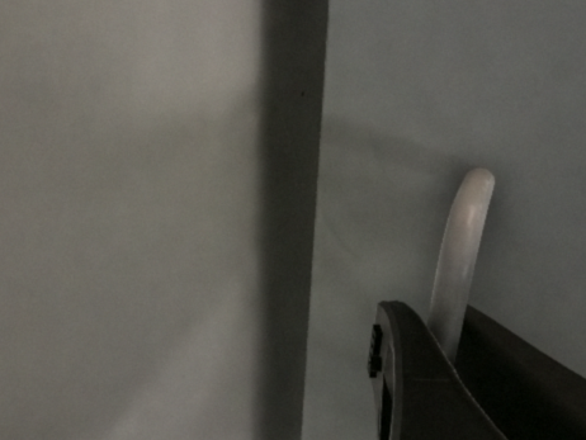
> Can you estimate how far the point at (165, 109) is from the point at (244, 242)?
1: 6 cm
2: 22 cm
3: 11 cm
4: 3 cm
1
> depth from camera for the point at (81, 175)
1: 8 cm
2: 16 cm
1
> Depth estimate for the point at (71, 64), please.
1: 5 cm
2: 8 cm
2
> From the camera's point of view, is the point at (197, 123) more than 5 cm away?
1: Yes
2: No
1
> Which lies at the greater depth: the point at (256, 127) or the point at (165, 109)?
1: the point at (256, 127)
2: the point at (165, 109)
1
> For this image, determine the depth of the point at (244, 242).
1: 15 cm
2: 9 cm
1
